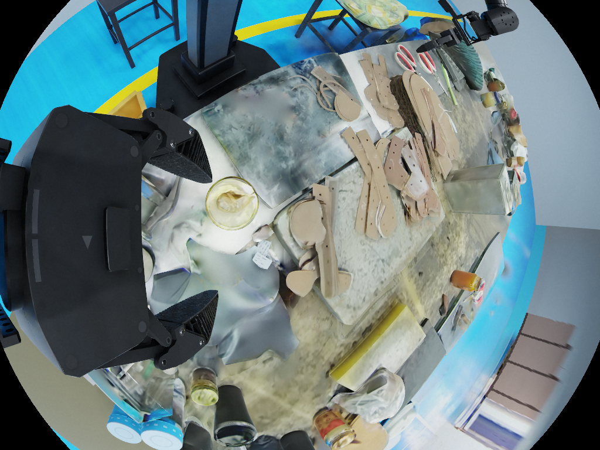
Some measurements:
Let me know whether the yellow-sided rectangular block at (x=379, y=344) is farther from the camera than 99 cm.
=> nope
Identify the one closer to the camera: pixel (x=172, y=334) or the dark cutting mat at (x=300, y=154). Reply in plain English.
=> Comparing pixel (x=172, y=334) with the dark cutting mat at (x=300, y=154), the nearer to the camera is pixel (x=172, y=334).
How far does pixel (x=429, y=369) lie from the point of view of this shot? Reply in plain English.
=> The distance from the camera to pixel (x=429, y=369) is 69.2 cm.
